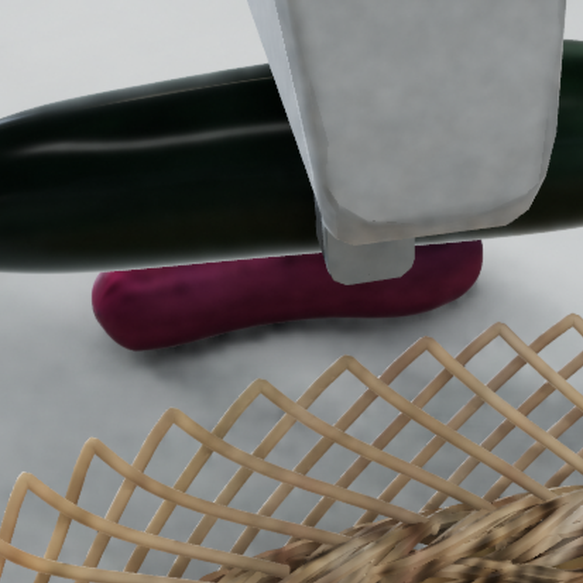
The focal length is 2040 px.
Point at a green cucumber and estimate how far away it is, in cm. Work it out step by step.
Location: (177, 194)
Opposite edges: (56, 101), (72, 273)
Apparent span = √((72 - 56)² + (273 - 101)²) = 173 px
Physical span ≈ 3.5 cm
Depth = focal length × physical span / apparent span = 2040 × 3.5 / 173 = 41.3 cm
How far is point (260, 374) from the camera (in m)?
0.55
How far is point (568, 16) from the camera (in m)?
0.71
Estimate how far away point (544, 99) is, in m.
0.32
